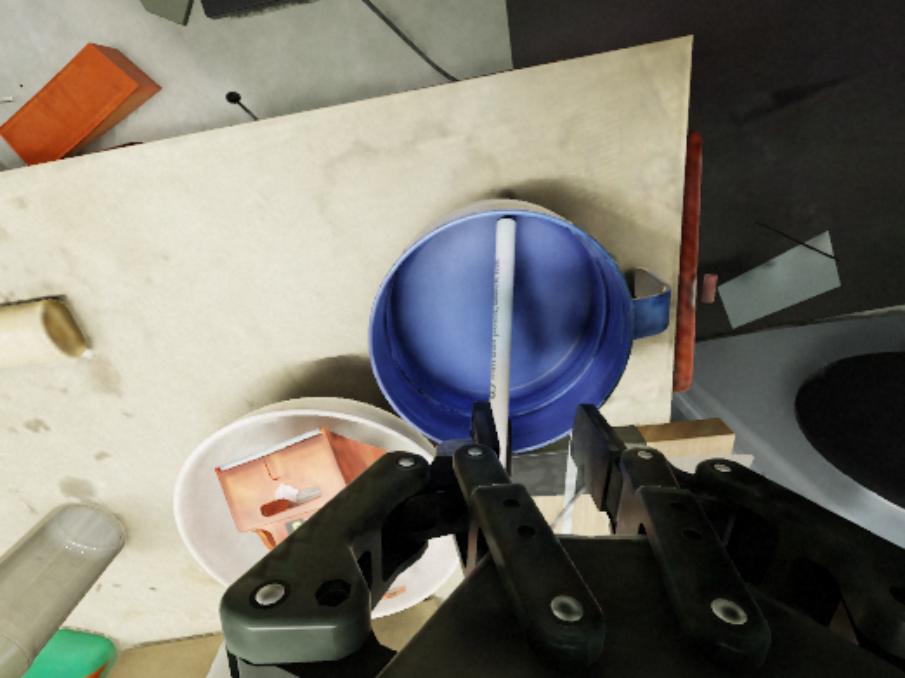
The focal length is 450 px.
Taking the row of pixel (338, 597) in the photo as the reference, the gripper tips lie above it.
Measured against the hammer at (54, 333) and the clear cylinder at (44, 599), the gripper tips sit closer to the hammer.
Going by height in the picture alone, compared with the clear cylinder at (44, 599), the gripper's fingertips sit higher.
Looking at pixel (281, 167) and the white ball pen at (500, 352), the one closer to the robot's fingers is the white ball pen at (500, 352).
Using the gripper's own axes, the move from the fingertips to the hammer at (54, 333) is 21.2 cm to the left, 2.2 cm up and 5.7 cm forward.
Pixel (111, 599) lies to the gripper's left.
